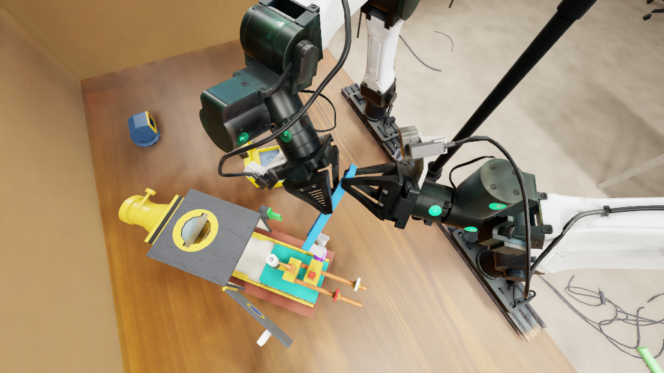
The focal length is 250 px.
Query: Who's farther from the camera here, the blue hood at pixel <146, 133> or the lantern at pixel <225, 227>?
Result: The blue hood.
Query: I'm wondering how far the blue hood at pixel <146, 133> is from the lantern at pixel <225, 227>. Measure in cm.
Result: 43.3 cm.
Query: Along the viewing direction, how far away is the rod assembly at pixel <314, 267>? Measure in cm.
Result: 48.8 cm.
